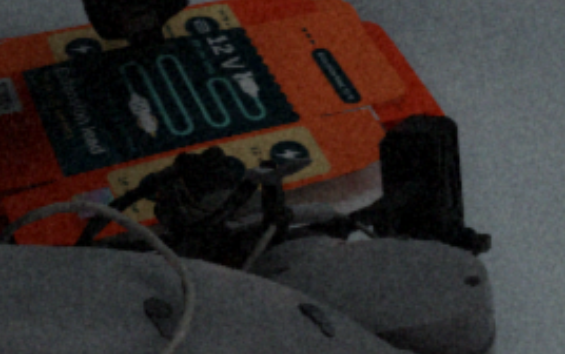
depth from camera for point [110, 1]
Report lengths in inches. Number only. 25.6
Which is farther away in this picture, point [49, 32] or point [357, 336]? point [49, 32]
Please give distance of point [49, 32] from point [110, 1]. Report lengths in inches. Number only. 3.9
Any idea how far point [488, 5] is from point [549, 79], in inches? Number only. 3.5
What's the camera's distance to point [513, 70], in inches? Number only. 30.1
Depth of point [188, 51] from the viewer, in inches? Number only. 28.4
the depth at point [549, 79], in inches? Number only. 29.9
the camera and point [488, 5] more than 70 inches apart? No.
